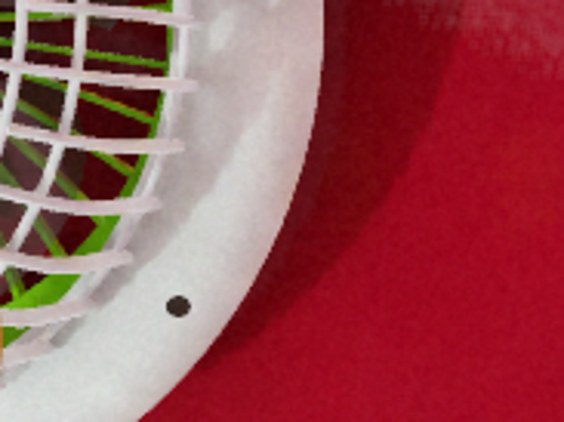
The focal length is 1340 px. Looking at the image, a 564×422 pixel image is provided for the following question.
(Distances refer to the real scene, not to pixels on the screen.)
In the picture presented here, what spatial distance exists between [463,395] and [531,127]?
77 millimetres

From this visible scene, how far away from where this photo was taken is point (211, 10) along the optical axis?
0.306m

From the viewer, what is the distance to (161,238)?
1.026ft

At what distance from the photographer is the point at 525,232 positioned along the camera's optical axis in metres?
0.367

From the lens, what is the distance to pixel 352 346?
14.74 inches

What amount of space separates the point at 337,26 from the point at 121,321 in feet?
0.350

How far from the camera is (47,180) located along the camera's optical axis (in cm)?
26.3

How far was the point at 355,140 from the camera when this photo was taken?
0.371m

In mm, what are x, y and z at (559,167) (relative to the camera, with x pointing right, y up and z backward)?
(77, 12, -365)

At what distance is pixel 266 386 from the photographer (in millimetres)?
378

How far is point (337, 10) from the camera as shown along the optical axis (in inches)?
14.52

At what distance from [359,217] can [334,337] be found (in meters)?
0.034

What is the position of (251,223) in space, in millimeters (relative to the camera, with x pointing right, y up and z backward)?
(-7, -3, -316)

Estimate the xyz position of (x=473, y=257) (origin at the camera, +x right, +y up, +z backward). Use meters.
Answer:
(0.053, -0.013, -0.369)

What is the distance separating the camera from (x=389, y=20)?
36.7 centimetres

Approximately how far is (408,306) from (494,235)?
3.1 cm
